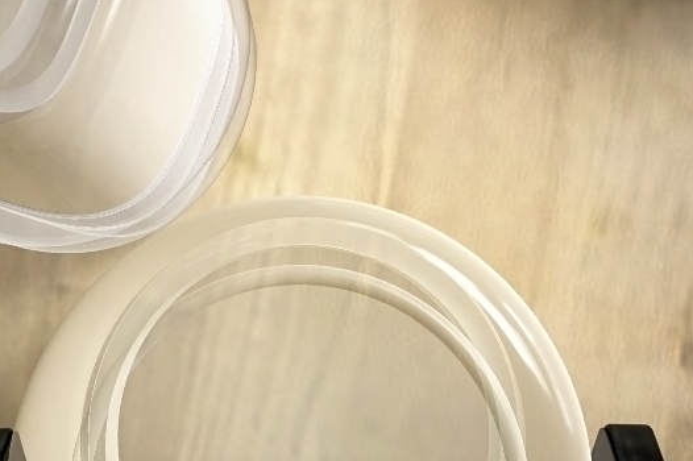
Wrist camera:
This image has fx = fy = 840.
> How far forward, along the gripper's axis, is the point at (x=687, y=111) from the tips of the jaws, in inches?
approx. 2.7in
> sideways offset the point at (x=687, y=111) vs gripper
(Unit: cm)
right: 8.3cm
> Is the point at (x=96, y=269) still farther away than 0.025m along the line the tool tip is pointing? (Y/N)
Y
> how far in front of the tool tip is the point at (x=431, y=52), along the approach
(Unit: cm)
approx. 7.7cm
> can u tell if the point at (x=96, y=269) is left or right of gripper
left
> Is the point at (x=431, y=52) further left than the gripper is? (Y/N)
N
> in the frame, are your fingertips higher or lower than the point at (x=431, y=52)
lower
